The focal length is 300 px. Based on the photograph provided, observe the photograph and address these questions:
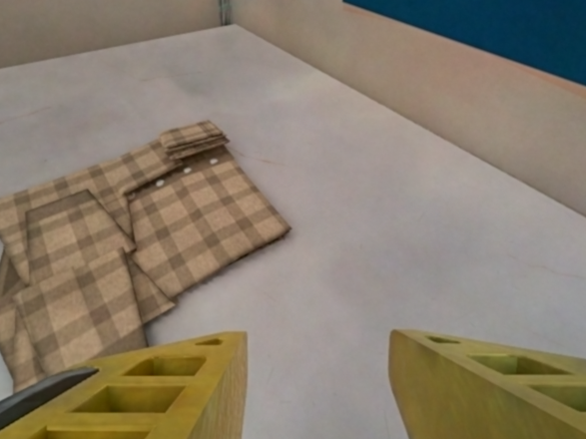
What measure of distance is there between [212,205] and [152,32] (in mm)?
642

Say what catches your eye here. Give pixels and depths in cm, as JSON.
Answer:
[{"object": "buttoned shirt", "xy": [63, 299], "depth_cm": 25.4}]

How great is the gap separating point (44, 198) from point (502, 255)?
20.56 inches

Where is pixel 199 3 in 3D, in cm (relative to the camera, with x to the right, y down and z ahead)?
(-25.8, -58.6, 71.4)

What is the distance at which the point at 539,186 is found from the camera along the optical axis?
45.4cm

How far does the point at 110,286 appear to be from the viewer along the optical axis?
26.8 cm

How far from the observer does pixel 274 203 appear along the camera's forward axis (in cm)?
36.9

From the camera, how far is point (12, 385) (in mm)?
228

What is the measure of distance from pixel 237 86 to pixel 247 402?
0.50 m

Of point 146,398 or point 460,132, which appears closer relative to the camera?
point 146,398

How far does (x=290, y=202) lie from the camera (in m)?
0.37

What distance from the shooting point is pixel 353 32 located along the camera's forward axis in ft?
1.74

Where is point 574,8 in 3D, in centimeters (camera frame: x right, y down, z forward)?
(30.7, -24.0, 33.1)

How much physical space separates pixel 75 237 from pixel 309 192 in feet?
0.87

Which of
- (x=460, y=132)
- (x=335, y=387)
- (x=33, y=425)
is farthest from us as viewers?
(x=460, y=132)

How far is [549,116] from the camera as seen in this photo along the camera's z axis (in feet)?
1.31

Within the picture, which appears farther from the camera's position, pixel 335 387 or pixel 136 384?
pixel 335 387

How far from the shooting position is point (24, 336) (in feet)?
0.78
